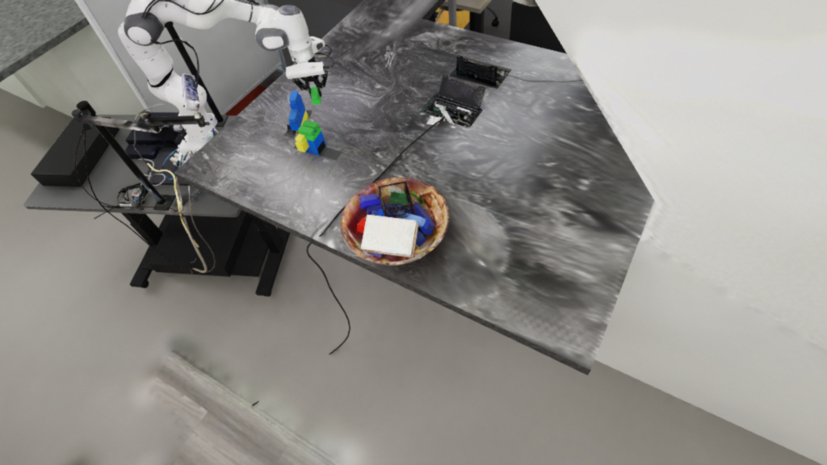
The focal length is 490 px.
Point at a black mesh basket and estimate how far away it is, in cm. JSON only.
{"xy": [409, 194], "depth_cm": 164.2}
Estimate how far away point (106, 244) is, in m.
3.025
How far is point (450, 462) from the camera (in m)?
2.117
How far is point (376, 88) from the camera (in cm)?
211.7
